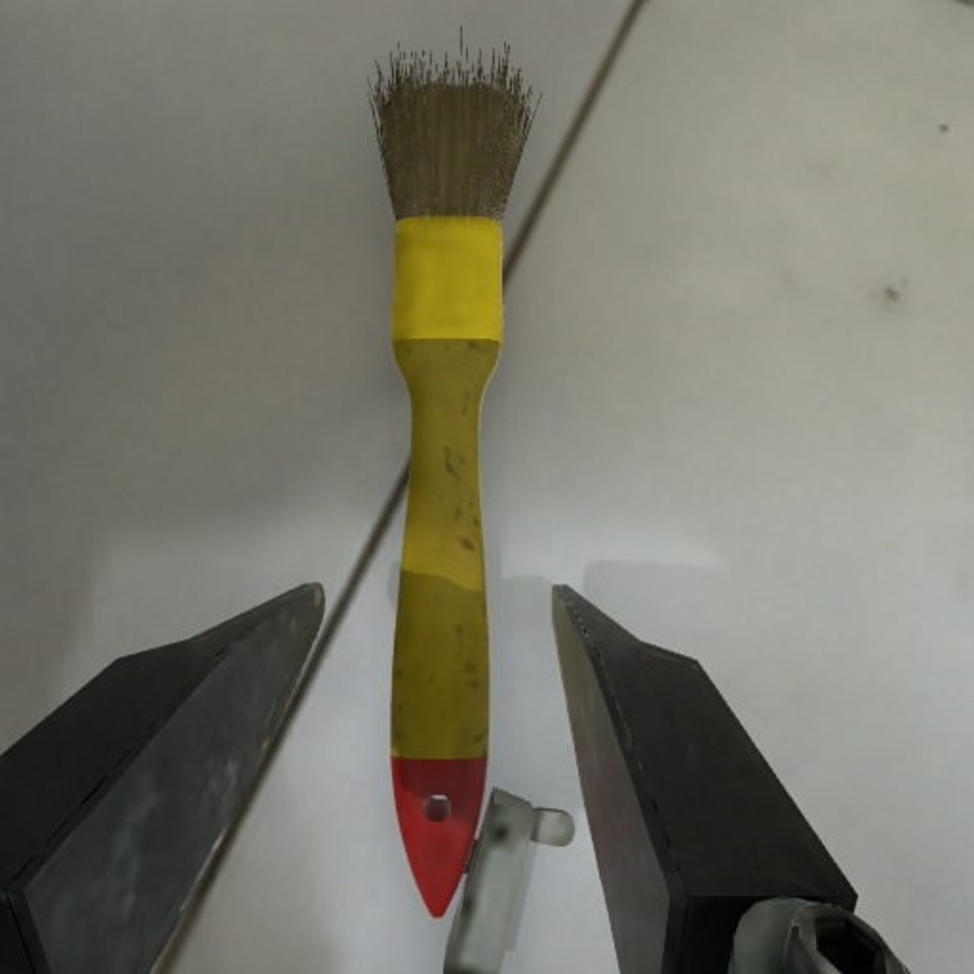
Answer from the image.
Q1. right shift needed to reach the surface at 404,295?
A. Yes
B. No
A1. B.

Q2. In the approach direction, what's the distance between the fingertips and the yellow brush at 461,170?
A. 17.2 inches
B. 4.2 inches
C. 8.5 inches
D. 2.1 inches
A2. D.

Q3. What lateral offset separates the yellow brush from the gripper's fingertips?
A3. right 0.1 inches

Q4. how far is the surface at 491,358 away from the gripper tips
A. 1.3 inches
B. 2.2 inches
C. 3.8 inches
D. 0.8 inches
A4. B.

